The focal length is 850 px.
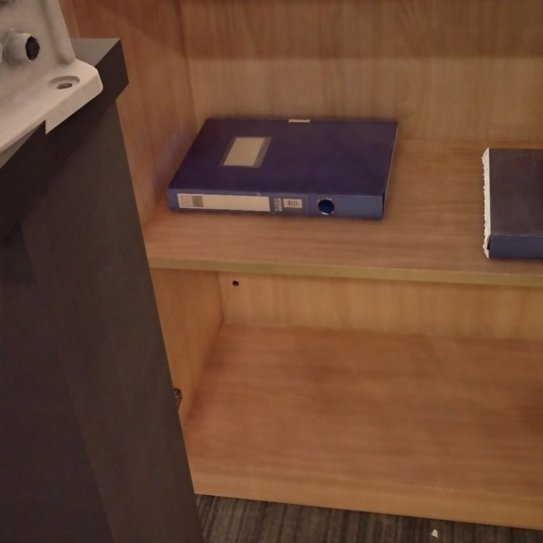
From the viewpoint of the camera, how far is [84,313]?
0.499m

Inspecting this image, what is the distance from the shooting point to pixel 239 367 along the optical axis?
1.588 metres

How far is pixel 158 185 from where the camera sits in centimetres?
129.3

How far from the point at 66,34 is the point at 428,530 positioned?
1105mm

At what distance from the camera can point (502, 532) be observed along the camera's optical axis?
133.5 centimetres

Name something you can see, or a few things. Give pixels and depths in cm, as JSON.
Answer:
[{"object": "dark blue folder", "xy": [232, 168], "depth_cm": 128.6}]

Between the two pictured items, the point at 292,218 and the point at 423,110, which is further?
the point at 423,110

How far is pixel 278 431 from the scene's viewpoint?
56.96 inches

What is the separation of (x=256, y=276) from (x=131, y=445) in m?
1.046

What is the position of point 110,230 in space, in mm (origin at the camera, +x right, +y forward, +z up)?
(-100, 532, 26)

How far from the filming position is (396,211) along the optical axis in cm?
122.2

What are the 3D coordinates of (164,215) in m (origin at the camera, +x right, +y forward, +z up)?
(-0.158, 1.266, 0.084)

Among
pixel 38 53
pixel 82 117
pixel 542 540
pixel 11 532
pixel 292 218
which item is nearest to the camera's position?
pixel 38 53

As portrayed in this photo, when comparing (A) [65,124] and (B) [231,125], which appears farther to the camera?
(B) [231,125]

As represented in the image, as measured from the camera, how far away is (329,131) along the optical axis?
4.455 ft

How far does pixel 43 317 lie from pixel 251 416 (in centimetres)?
105.4

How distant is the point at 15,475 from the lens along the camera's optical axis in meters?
0.542

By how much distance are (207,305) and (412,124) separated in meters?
0.502
